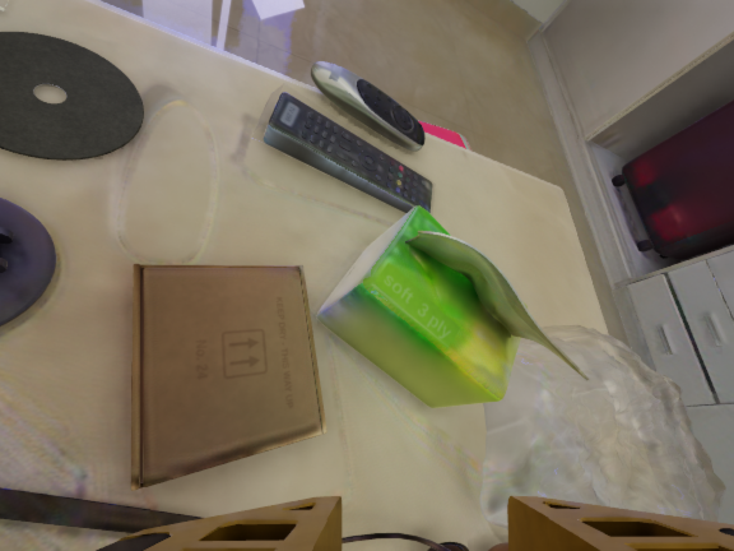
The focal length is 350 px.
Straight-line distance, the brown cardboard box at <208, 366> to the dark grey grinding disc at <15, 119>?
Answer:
~19.6 cm
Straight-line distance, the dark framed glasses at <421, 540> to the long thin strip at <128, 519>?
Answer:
~15.9 cm
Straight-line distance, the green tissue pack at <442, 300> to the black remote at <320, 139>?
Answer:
~18.1 cm
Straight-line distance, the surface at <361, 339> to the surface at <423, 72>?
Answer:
~136.0 cm
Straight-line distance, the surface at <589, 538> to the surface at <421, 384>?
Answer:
~22.2 cm
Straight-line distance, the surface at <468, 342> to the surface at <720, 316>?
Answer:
~137.0 cm
